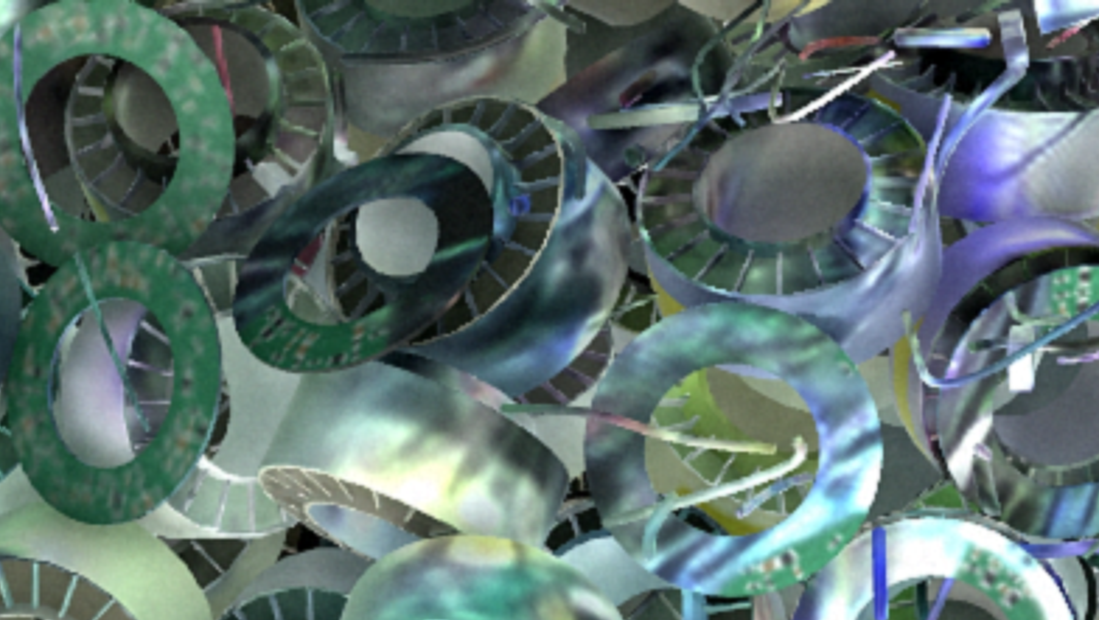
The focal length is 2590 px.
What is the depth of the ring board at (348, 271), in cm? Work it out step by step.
Actual size: about 6.5 cm
Edges: (241, 336), (487, 188)
Size in pixels = sqrt((487 - 241)^2 + (336 - 188)^2) = 287 px
Depth = focal length * actual size / size in pixels = 2590 * 6.5 / 287 = 58.7 cm
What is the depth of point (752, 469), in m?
0.646
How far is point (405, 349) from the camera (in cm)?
58.9
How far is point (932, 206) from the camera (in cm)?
57.8
